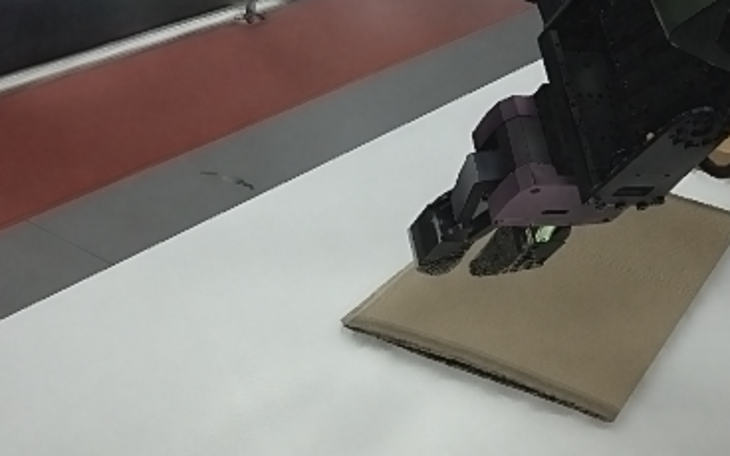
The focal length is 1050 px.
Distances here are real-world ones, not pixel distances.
The distance separating point <38, 288> and point <427, 227> is roughly 189.1 cm.
The direct distance between point <183, 355> and point <272, 254> works out to 15.1 cm.
The distance from the camera to point <272, 254> is 85.9 cm.
The estimated depth of point <183, 355> from the camera is 73.4 cm.
Out of point <427, 227> and point <471, 334>, closest to the camera is point <427, 227>.
